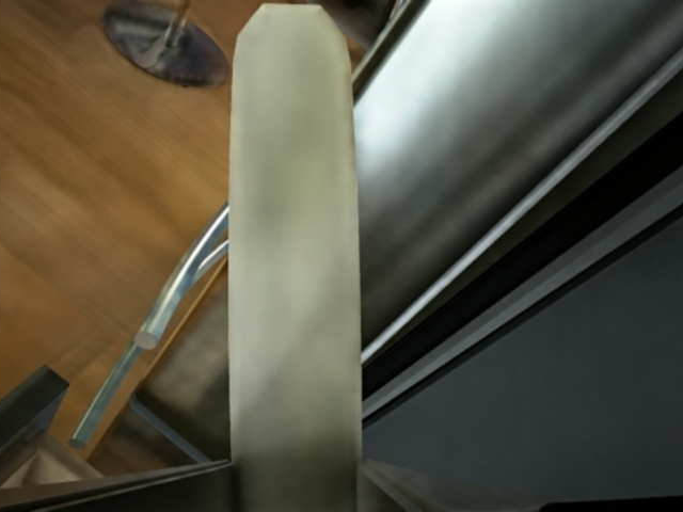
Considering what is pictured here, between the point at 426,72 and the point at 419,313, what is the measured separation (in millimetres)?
107

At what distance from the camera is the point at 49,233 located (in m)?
1.38

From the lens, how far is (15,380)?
1128 millimetres

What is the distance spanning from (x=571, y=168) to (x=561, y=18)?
0.156ft

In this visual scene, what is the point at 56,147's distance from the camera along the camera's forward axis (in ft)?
5.10

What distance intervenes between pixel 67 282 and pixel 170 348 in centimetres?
115.1

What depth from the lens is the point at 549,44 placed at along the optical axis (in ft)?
0.56

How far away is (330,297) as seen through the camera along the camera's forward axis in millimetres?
77

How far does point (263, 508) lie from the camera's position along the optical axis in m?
0.08

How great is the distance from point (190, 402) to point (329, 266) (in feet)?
1.00

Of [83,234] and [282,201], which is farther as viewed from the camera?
[83,234]

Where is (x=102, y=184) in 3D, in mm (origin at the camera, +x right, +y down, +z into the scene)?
(-709, -214, 1568)

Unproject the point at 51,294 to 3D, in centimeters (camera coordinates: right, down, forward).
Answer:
(-70.4, 9.5, 128.3)

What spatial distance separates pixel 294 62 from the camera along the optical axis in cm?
7.2

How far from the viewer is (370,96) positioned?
7.89 inches

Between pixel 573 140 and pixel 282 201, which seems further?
pixel 573 140
